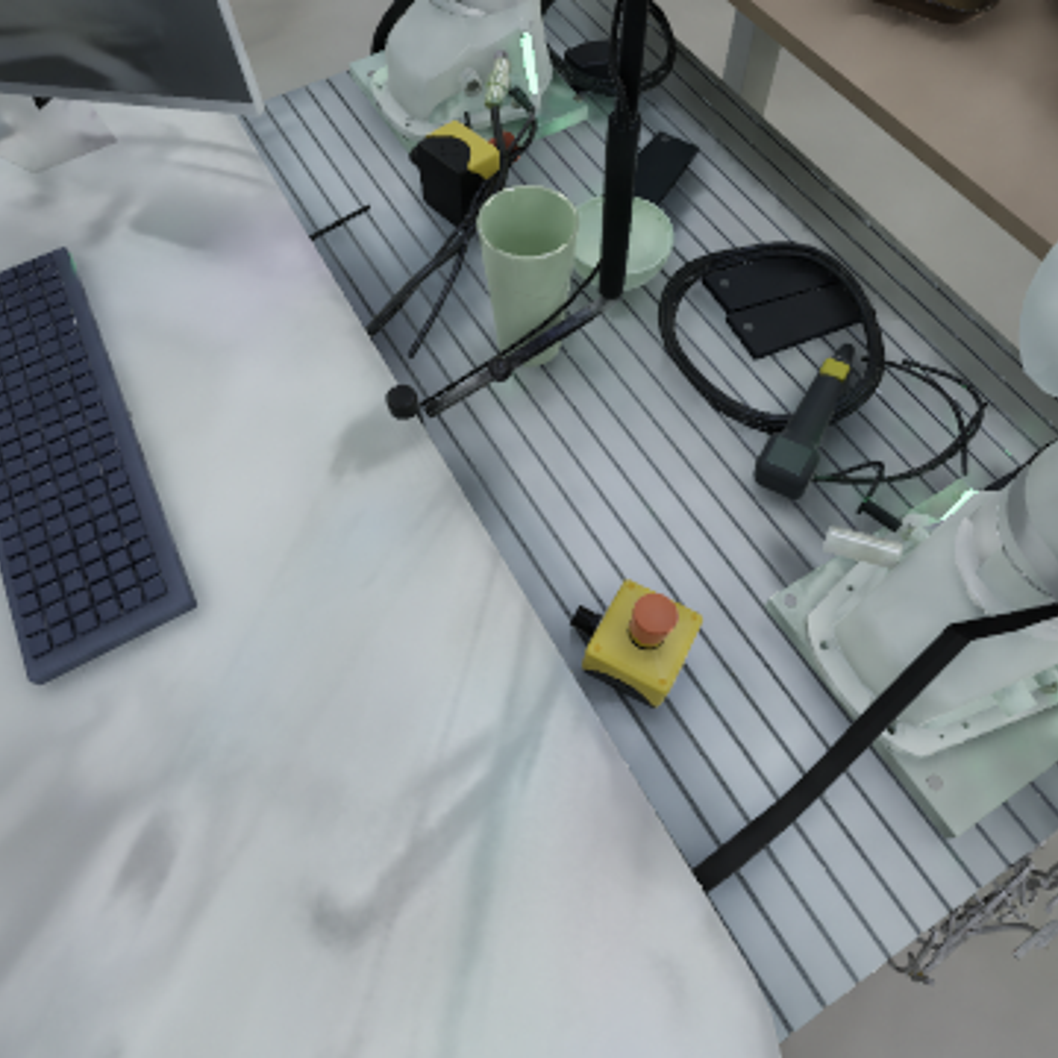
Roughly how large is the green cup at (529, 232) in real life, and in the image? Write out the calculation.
Physical size ~ 11.7 cm
Endpoints: (521, 185), (544, 320)
Size in pixels = sqrt((544 - 521)**2 + (320 - 185)**2) = 137 px
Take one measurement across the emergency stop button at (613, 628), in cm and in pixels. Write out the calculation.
Physical size ~ 10.0 cm
Endpoints: (576, 610), (682, 663)
Size in pixels = sqrt((682 - 576)**2 + (663 - 610)**2) = 119 px
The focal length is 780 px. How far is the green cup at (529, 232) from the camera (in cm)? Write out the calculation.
Depth = focal length * physical size / size in pixels = 780 * 11.7 / 137 = 66.6 cm
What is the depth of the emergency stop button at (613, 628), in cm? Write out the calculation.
Depth = focal length * physical size / size in pixels = 780 * 10.0 / 119 = 65.5 cm
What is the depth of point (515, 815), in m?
0.554
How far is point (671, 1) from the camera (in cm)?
225.4
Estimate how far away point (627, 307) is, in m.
0.834
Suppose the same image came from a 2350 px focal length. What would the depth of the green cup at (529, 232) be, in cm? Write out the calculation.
Depth = focal length * physical size / size in pixels = 2350 * 11.7 / 137 = 200.7 cm
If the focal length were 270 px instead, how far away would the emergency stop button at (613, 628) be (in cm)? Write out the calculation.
Depth = focal length * physical size / size in pixels = 270 * 10.0 / 119 = 22.7 cm
